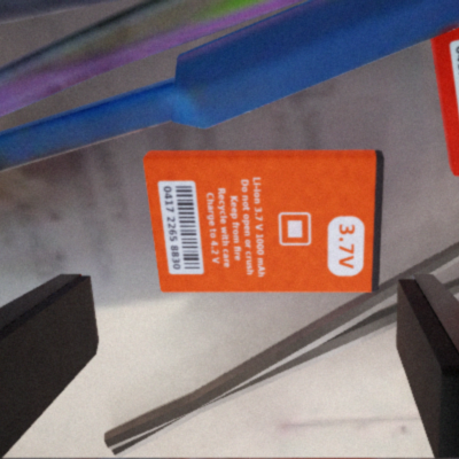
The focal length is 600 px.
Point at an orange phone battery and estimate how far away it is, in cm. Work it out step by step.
Pixel: (288, 203)
Opposite edges: (151, 221), (381, 221)
Size in the image = 381 - 151 = 230 px
Physical size ≈ 5.1 cm
Distance from the camera = focal length × physical size / size in the image = 600 × 5.1 / 230 = 13.3 cm
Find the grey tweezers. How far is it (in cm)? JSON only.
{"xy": [343, 328], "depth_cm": 14.7}
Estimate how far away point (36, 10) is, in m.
0.066
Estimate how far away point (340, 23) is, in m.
0.112
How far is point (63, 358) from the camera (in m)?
0.104
